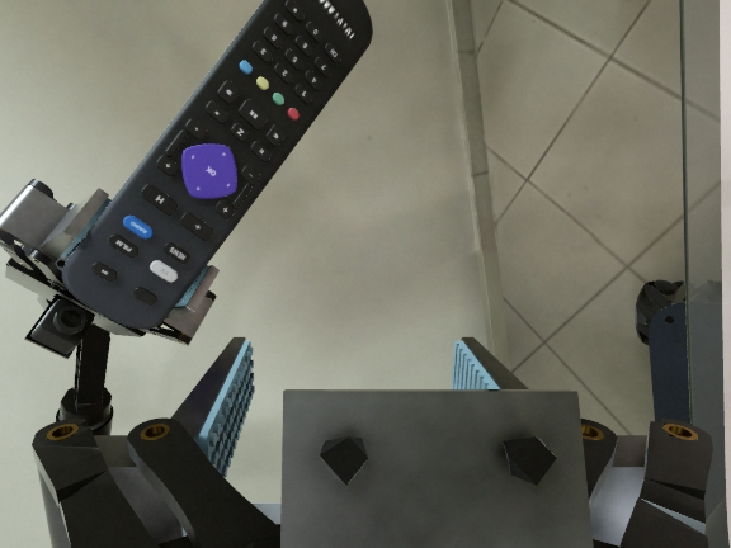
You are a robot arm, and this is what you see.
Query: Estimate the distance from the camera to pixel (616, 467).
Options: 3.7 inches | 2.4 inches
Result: 3.7 inches
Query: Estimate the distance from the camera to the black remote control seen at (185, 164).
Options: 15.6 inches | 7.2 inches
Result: 7.2 inches
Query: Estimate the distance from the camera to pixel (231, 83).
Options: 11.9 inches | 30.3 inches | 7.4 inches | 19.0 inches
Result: 7.4 inches
